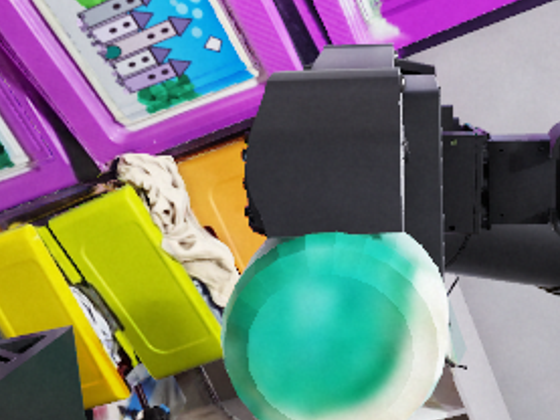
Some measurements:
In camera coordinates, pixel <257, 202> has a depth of 11.8 centimeters.
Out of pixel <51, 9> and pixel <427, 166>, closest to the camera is pixel <427, 166>.
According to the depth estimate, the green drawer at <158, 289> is 110.8 centimeters from the camera.
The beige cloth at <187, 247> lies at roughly 108.5 centimeters from the camera.
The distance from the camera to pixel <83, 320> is 112.3 centimeters.
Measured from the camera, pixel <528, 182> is 27.5 centimeters away.
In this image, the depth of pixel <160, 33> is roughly 98.3 centimeters.
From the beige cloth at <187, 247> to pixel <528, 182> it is 84.7 centimeters.
